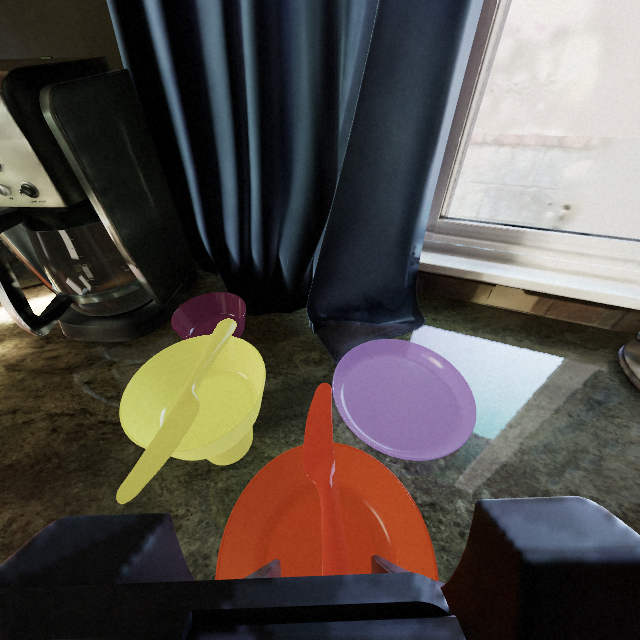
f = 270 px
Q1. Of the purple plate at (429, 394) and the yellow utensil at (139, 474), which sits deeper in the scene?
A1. the purple plate

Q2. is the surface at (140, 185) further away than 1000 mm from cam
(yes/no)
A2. no

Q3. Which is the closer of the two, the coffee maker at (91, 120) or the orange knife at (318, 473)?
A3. the orange knife

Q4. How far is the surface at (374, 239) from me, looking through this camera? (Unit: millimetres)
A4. 383 mm

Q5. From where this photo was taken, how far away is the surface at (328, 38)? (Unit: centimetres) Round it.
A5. 30 cm

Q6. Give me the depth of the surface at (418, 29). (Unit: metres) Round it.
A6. 0.28 m

